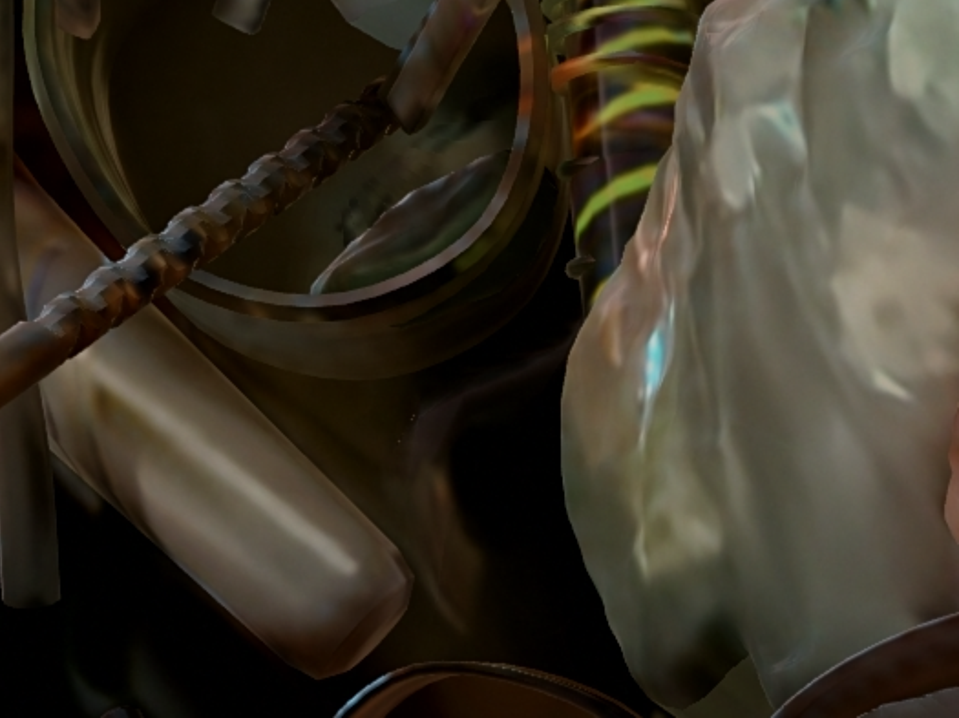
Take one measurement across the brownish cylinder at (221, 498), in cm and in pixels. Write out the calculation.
Actual size ≈ 4.8 cm
Opposite edges: (166, 555), (284, 436)
Size in the image = √((284 − 166)² + (555 − 436)²) = 168 px
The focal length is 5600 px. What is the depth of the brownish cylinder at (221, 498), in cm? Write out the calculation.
Depth = focal length × actual size ÷ size in the image = 5600 × 4.8 ÷ 168 = 160.0 cm
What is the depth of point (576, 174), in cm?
150.0
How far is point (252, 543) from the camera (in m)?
1.597
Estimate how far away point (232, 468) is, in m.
1.602
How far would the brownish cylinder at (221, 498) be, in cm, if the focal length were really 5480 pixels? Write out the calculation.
Depth = focal length × actual size ÷ size in the image = 5480 × 4.8 ÷ 168 = 156.6 cm
